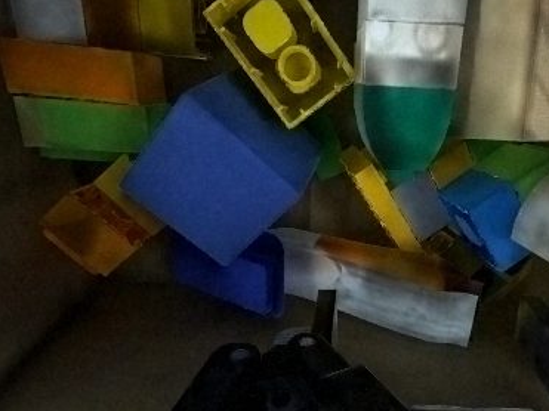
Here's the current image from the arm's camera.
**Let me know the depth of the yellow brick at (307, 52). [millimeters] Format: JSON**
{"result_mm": 142}

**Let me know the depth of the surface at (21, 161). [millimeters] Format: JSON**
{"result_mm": 181}

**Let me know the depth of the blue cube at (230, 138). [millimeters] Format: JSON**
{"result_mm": 140}

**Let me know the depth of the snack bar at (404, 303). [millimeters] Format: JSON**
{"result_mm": 164}

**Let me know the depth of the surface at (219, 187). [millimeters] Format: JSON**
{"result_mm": 150}

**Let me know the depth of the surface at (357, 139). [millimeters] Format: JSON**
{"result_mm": 193}

